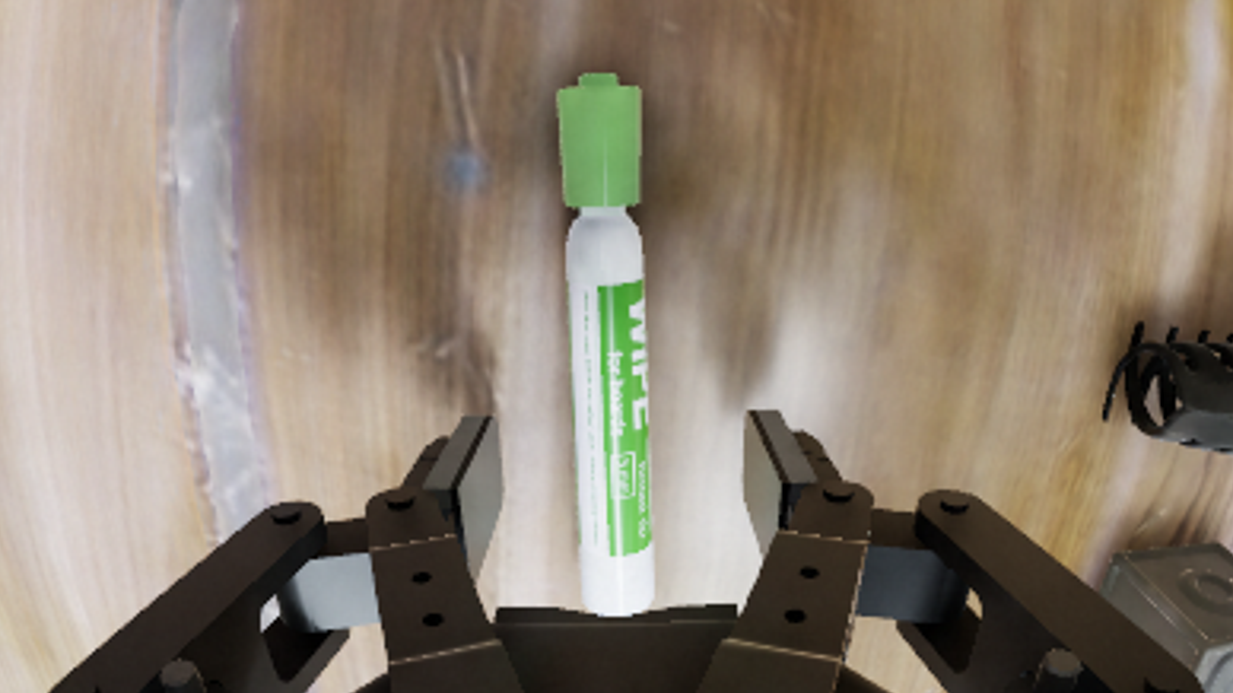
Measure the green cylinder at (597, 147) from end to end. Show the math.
Actual size ~ 2.7 cm
Opposite edges: (597, 73), (597, 206)
Size in the image = 206 - 73 = 133 px
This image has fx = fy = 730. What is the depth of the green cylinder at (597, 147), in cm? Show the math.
Distance = focal length * actual size / size in the image = 730 * 2.7 / 133 = 14.8 cm
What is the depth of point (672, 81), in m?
0.150
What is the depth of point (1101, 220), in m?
0.158
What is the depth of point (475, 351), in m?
0.168
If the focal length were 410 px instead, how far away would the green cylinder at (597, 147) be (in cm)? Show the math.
Distance = focal length * actual size / size in the image = 410 * 2.7 / 133 = 8.3 cm
